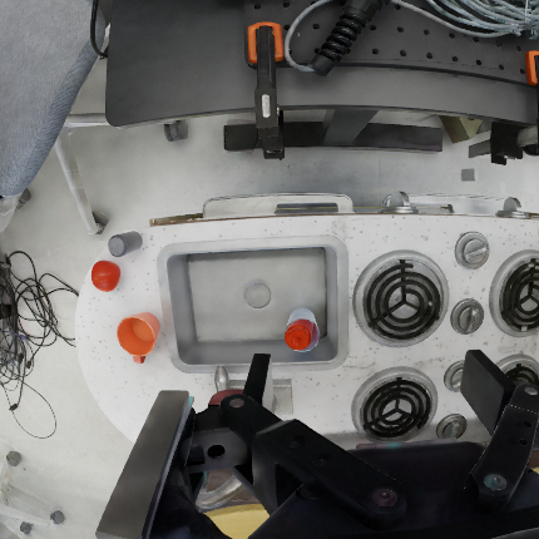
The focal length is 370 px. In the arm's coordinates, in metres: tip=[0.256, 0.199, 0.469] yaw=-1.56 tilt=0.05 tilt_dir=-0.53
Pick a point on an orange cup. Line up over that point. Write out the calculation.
Orange cup: at (146, 334)
Going straight down, the gripper lands at: (318, 247)
Error right in the image ≈ -0.246 m
Error up in the image ≈ -0.105 m
Image right, in the arm's axes = (cos(yaw), sin(yaw)) = (cos(-1.56), sin(-1.56)) = (0.011, -1.000)
Image up, in the arm's axes = (-sin(yaw), cos(yaw)) = (1.000, 0.011)
Move = error right · image right + error up · image up = -0.246 · (0.011, -1.000) + (-0.105) · (1.000, 0.011) = (-0.108, 0.245) m
New position = tip + move = (0.256, 0.199) + (-0.108, 0.245) = (0.148, 0.444) m
Length of the move = √((-0.108)² + 0.245²) = 0.268 m
Already lined up (within 0.02 m)? 0.268 ≥ 0.02, so no
